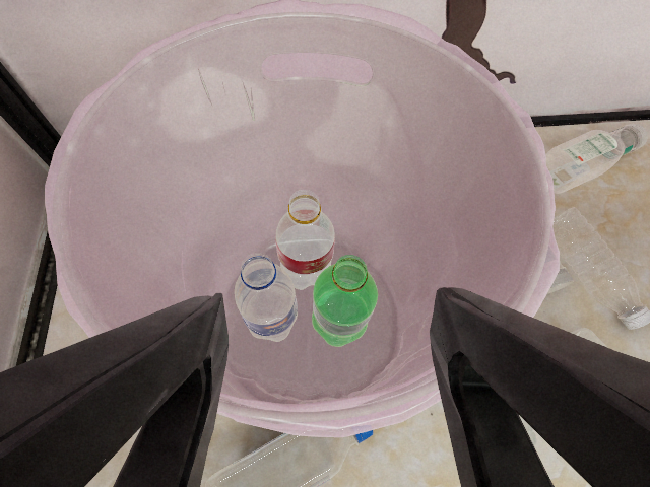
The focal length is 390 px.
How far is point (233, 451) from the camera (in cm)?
40.1
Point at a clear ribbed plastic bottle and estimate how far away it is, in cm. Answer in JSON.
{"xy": [573, 246], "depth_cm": 47.6}
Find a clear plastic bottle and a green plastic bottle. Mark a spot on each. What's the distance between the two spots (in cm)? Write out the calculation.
Clear plastic bottle: at (267, 288), depth: about 32.1 cm
Green plastic bottle: at (340, 324), depth: about 34.5 cm
Gap in the image plane: about 7.1 cm
Depth gap = 34.5 - 32.1 = 2.4 cm
Straight-line distance = sqrt(gap in the image plane^2 + depth gap^2) = sqrt(7.1^2 + 2.4^2) = 7.5 cm
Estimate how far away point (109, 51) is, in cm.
47.9
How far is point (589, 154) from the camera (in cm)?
52.6
